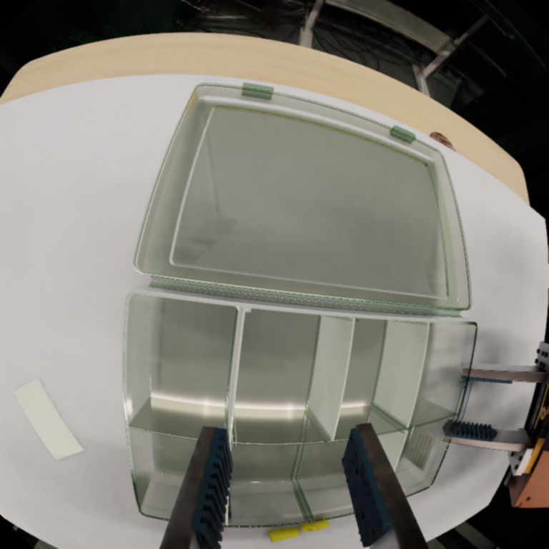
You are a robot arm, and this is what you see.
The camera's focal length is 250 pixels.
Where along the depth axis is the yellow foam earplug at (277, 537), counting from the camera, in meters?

Roughly 0.121 meters.

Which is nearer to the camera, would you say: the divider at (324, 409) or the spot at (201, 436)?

The spot at (201, 436).

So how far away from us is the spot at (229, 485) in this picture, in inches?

Roughly 2.7 inches.

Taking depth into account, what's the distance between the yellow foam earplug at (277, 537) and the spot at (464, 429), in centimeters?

Roughly 16.9 centimeters.

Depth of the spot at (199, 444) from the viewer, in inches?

Roughly 2.7 inches.

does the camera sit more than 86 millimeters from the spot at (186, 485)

Nope.

